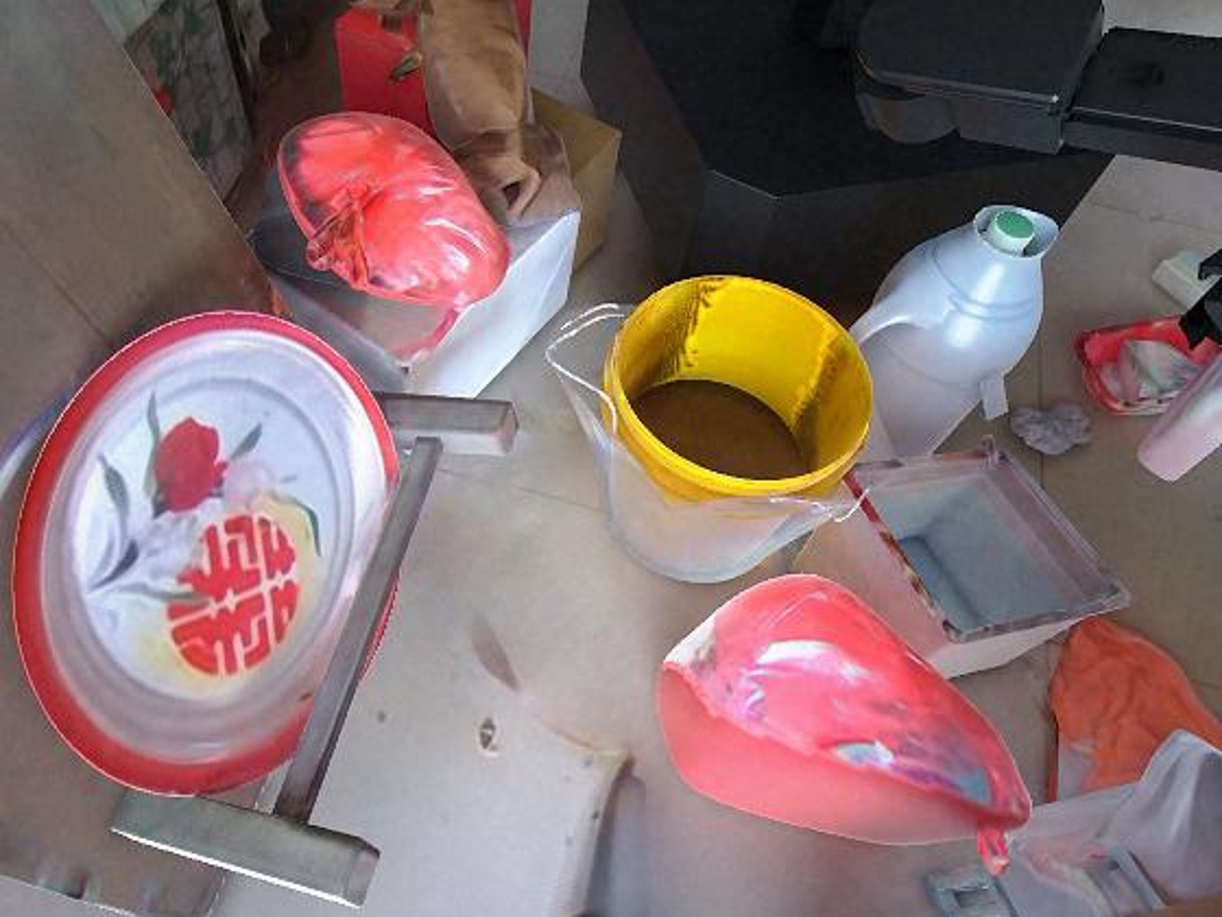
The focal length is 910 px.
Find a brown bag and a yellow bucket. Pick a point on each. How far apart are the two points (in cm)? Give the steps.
Brown bag: at (472, 12), depth ≈ 103.1 cm
Yellow bucket: at (677, 402), depth ≈ 107.8 cm
Difference across the image ≈ 50.3 cm
Depth difference = 107.8 - 103.1 = 4.7 cm
Total distance = sqrt(difference across the image^2 + depth difference^2) = sqrt(50.3^2 + 4.7^2) = 50.5 cm
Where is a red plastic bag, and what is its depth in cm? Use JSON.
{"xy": [788, 656], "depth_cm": 74.6}
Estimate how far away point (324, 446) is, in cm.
86.8
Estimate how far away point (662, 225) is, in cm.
127.9
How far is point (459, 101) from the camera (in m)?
1.040
